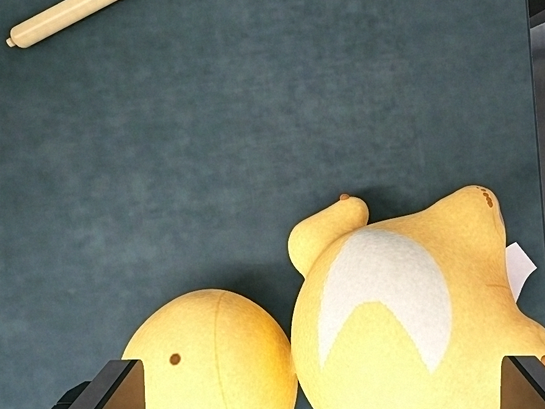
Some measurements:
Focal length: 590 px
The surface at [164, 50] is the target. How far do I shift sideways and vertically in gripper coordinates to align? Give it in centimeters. left: 8.7 cm; up: 10.6 cm
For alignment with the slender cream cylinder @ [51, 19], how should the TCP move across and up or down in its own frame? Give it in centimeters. left: 14.5 cm; up: 12.1 cm
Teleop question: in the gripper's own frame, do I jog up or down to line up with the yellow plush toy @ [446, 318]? down
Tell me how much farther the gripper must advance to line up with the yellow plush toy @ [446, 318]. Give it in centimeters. 8.9 cm
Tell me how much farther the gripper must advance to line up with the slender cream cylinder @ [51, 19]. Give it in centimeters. 18.8 cm
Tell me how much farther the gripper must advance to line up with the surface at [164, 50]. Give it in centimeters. 20.0 cm
